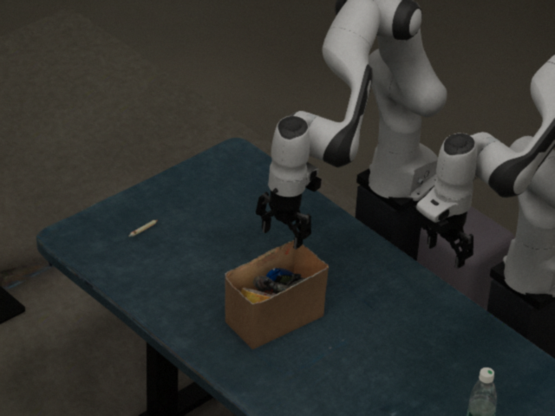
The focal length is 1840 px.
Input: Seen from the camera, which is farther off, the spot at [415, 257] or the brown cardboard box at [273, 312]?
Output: the spot at [415, 257]
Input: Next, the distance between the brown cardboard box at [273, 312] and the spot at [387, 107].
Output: about 0.70 meters
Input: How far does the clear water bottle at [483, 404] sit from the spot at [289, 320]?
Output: about 0.59 meters
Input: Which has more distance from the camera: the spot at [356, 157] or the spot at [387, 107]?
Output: the spot at [356, 157]
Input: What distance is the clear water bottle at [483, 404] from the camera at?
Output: about 4.15 meters
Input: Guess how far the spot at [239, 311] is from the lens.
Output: about 4.46 meters
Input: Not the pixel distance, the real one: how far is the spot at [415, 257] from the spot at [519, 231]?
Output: about 0.58 meters
